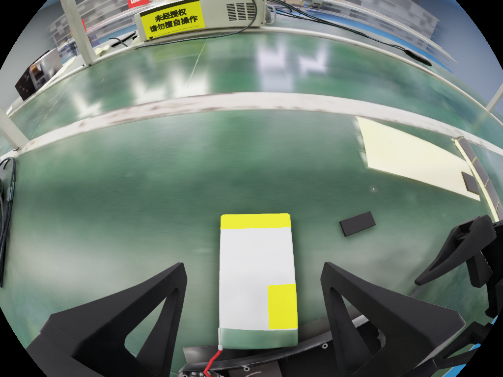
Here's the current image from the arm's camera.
Tell me which way, left or right, the TCP should go for the cream paper sheet at (412,164).
Answer:
right
Up or down in the image to point at the cream paper sheet at (412,164)?
Answer:
I'd say up.
What's the horizontal offset of the point at (383,130) from the tool tip in this view?
Answer:
I'd say 19.9 centimetres to the right.
How far apart are the jaw tips and the white battery pack at (261,252)?
Answer:
Estimated at 4.0 centimetres.
Should the arm shift up or down, in the image from its camera, to be aimed at the point at (383,130)?
Answer:
Direction: up.
gap between jaw tips and the point at (367,85)?
Answer:
Close to 43.6 centimetres.
